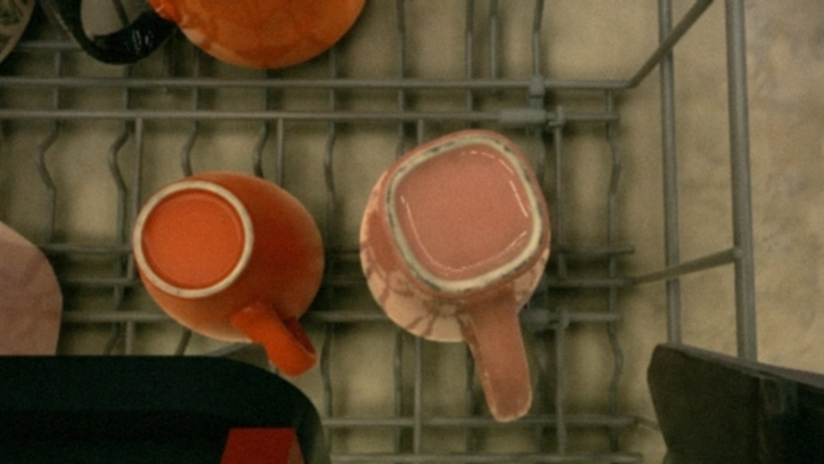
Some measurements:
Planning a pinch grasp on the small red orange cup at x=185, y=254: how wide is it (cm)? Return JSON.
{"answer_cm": 7.0}
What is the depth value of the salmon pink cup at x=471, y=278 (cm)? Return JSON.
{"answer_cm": 17.7}
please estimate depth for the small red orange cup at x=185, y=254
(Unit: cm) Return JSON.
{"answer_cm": 21.1}
